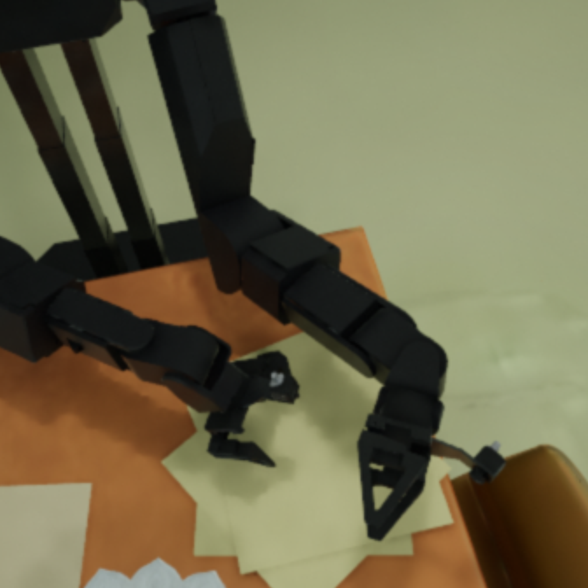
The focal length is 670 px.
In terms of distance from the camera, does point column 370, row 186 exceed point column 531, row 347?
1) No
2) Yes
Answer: 2) Yes
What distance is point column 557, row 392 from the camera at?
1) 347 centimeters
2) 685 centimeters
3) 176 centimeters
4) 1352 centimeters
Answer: 3) 176 centimeters
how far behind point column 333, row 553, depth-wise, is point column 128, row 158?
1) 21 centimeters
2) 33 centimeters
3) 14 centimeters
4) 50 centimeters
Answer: 2) 33 centimeters
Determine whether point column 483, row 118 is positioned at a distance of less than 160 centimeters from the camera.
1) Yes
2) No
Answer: 2) No
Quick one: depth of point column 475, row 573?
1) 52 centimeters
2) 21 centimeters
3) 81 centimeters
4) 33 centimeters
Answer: 3) 81 centimeters
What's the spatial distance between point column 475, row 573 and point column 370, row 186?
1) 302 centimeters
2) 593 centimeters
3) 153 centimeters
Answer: 3) 153 centimeters
